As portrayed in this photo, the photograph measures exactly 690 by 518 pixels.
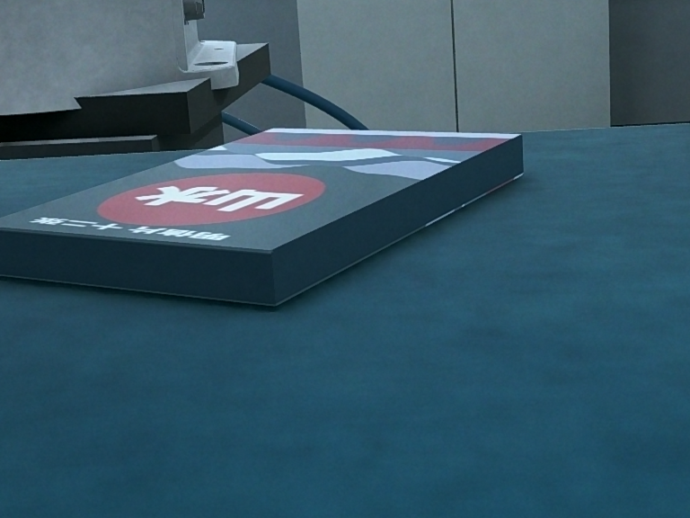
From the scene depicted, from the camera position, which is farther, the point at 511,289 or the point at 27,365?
the point at 511,289

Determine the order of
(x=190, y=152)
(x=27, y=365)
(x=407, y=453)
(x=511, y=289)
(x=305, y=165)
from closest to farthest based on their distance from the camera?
(x=407, y=453) → (x=27, y=365) → (x=511, y=289) → (x=305, y=165) → (x=190, y=152)

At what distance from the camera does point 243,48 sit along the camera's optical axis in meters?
0.740

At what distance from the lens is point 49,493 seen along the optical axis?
0.210 meters

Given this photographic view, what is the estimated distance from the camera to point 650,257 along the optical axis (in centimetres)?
32.1

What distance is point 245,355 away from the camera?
270 millimetres

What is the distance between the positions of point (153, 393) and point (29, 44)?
35.3 cm

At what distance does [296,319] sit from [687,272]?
0.093m

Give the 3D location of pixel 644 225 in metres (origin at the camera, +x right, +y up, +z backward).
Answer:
(0.081, 0.009, -0.353)

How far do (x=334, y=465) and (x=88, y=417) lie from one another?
5.4 centimetres

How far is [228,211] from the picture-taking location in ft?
1.104

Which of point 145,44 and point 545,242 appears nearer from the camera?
point 545,242

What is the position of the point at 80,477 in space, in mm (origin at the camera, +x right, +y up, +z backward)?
(-44, -36, -216)

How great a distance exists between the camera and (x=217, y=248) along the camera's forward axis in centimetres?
30.2

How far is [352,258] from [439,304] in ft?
0.128

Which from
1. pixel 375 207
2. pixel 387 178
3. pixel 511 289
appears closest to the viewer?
pixel 511 289

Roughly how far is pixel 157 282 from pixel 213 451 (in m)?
0.098

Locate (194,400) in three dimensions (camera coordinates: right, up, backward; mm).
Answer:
(-28, -27, -247)

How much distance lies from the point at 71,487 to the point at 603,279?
0.145 metres

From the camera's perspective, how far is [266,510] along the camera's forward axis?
7.83 inches

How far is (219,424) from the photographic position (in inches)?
9.22

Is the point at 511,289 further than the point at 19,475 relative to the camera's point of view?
Yes

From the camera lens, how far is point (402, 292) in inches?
12.06
